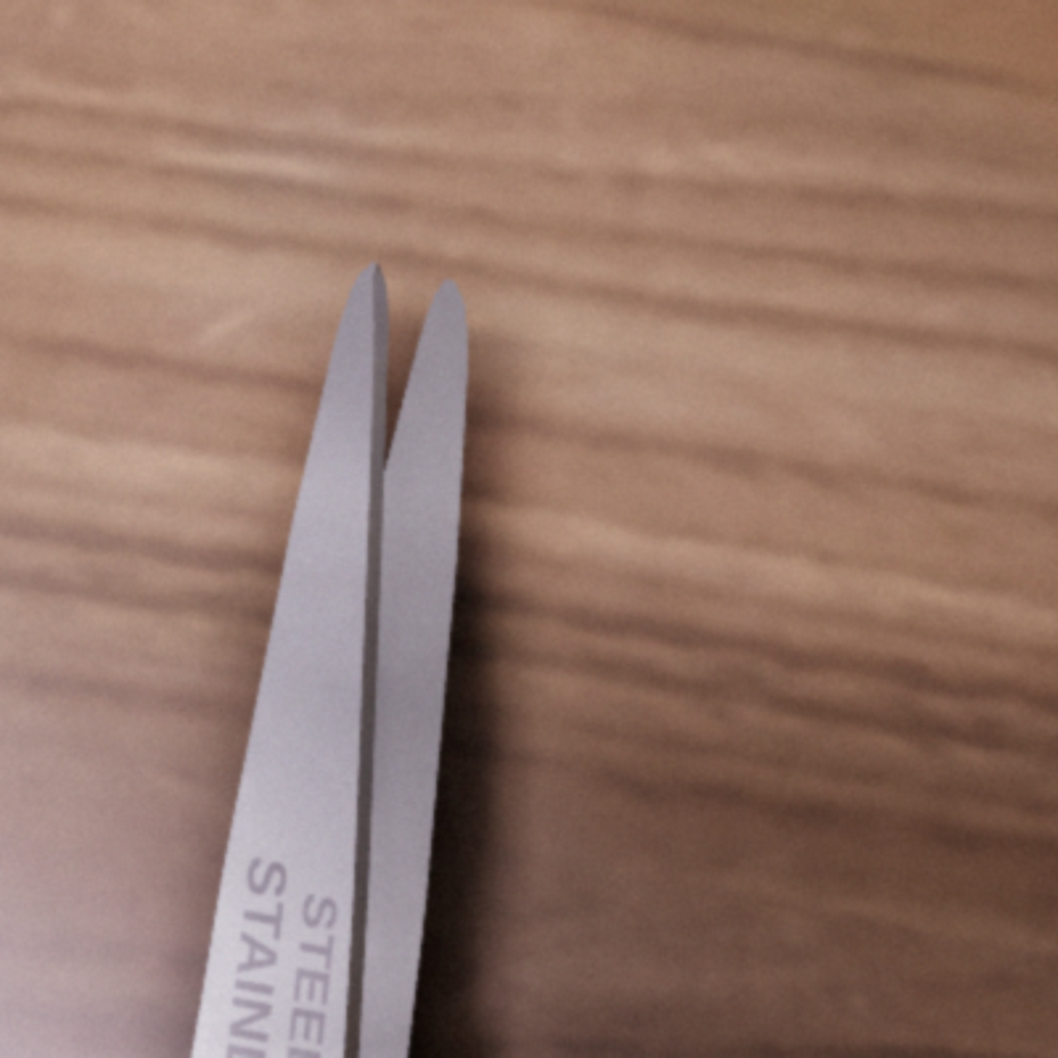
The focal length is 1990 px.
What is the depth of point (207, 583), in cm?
18.0
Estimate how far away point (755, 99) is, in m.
0.193
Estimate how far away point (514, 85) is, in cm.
19.2
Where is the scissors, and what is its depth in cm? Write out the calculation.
Pixel: (366, 675)
Endpoints: (264, 656), (444, 686)
Size in pixels = √((444 - 264)² + (686 - 656)²) = 182 px
Real size ≈ 1.5 cm
Depth = focal length · real size / size in pixels = 1990 · 1.5 / 182 = 16.4 cm
